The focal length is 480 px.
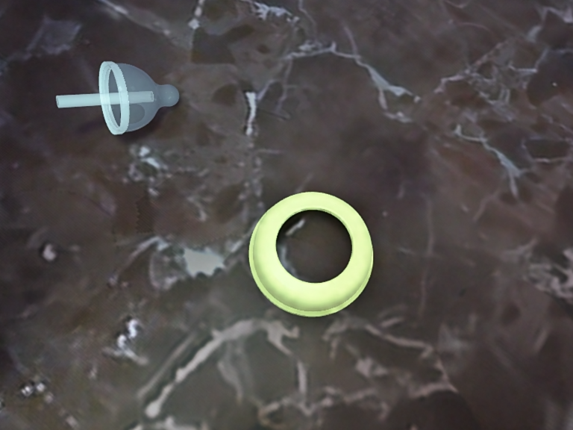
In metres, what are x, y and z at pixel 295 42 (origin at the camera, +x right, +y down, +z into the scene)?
(0.005, -0.105, 0.293)

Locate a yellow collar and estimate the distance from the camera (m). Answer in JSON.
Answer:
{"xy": [262, 266], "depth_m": 0.230}

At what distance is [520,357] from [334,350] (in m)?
0.09

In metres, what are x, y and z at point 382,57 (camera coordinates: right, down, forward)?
(0.058, -0.095, 0.293)

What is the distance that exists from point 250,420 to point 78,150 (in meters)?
0.17

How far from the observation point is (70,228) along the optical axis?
25.1cm

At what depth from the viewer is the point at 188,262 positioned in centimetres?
24.8

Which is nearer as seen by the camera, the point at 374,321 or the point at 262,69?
the point at 374,321

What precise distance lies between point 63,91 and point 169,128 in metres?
0.07

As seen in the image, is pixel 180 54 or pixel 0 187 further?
pixel 180 54

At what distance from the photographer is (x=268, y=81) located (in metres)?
0.28

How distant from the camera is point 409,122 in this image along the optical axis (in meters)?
0.28

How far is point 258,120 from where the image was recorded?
275mm

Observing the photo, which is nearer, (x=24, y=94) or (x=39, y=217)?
(x=39, y=217)

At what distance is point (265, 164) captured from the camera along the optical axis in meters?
0.27

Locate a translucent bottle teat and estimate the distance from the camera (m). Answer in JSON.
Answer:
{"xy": [122, 92], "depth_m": 0.239}

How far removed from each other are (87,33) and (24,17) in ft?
0.13

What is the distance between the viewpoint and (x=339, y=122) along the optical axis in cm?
27.7

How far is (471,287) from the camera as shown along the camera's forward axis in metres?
0.25
